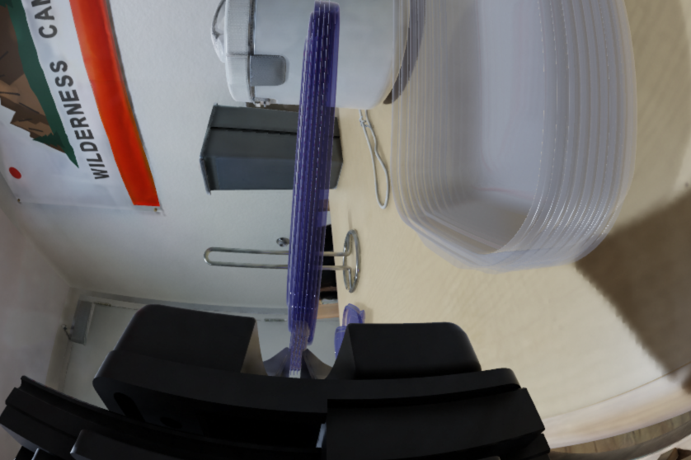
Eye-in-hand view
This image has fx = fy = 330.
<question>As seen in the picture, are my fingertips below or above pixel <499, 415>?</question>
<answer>above</answer>
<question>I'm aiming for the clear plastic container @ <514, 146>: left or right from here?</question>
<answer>right</answer>
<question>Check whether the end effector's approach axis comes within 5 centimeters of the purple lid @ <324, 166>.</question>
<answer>no</answer>
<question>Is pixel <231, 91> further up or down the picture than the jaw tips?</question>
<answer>up</answer>
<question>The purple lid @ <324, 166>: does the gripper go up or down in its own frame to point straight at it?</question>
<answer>up</answer>
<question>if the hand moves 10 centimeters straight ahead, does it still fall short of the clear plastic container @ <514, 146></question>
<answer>no</answer>
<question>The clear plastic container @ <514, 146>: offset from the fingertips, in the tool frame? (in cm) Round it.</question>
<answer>right: 12 centimeters; up: 9 centimeters; forward: 5 centimeters</answer>
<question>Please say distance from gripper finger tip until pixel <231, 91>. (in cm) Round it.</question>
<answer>about 36 centimeters</answer>
